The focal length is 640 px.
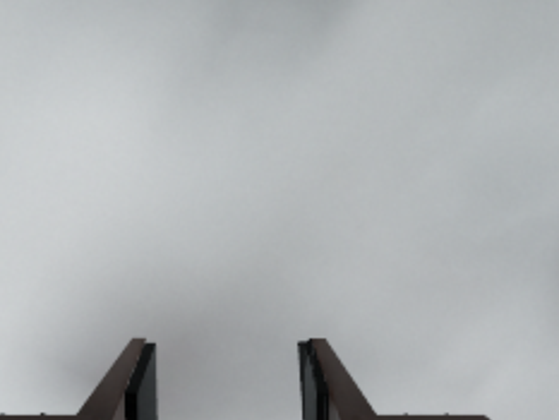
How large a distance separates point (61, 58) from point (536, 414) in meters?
0.37

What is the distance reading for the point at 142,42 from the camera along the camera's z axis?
0.959 feet

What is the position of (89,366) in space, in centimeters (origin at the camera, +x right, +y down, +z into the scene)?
(-10.6, 8.6, 34.6)

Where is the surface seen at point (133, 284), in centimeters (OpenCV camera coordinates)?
(-8.0, 3.9, 33.5)

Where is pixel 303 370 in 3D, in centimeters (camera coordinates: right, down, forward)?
(0.6, 4.5, 18.1)

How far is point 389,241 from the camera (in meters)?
0.36

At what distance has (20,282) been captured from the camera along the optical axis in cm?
31.8

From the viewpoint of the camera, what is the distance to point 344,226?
35.3 centimetres

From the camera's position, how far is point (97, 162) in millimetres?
307

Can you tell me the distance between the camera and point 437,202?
36.3cm

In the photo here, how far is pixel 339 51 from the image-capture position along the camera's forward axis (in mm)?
318

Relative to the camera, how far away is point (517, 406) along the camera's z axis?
0.43 m

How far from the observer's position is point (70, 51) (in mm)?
286
